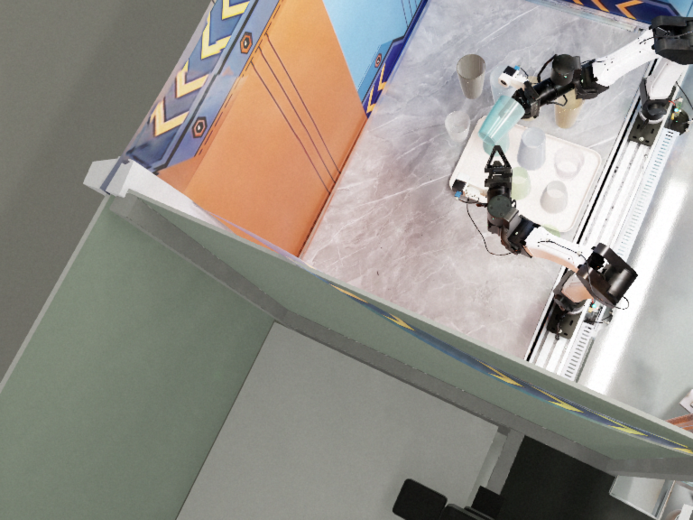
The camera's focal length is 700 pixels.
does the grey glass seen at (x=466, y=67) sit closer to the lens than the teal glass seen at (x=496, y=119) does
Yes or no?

No

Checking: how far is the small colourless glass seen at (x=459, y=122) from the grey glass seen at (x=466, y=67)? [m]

0.16 meters

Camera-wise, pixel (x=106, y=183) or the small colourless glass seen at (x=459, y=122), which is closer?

Pixel (x=106, y=183)

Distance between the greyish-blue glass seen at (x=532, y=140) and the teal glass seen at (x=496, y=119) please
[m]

0.19 meters

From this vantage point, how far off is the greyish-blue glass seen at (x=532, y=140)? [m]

1.95 meters

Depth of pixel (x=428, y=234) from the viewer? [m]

2.08 meters

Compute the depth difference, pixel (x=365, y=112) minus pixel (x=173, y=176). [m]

0.84 meters

